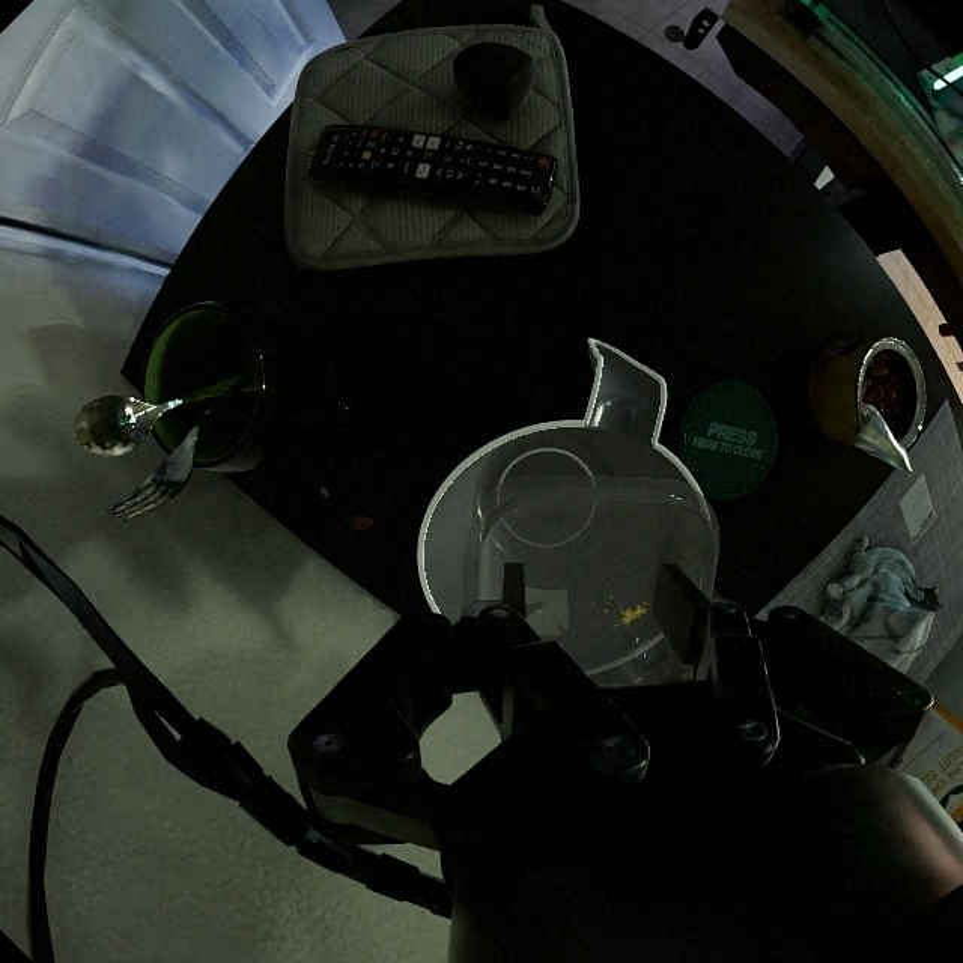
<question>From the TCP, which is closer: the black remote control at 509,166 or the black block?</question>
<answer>The black remote control is the nearer one.</answer>
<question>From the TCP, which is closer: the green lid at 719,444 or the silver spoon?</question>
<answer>The green lid is the nearer one.</answer>
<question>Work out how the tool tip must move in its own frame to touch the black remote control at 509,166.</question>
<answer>In the gripper's frame, the offset from the fingertips to the black remote control at 509,166 is 3.0 cm to the left, 21.4 cm up and 11.5 cm forward.</answer>
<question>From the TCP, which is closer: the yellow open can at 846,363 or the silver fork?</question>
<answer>The silver fork is the nearer one.</answer>
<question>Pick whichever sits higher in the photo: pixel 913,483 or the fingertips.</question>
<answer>Pixel 913,483 is higher in the photo.</answer>
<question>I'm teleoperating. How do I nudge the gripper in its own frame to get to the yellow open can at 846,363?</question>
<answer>It's 21.3 cm to the right, 10.4 cm up and 11.3 cm forward.</answer>
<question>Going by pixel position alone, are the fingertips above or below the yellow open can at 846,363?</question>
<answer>The fingertips appear below the yellow open can at 846,363 in the photo.</answer>
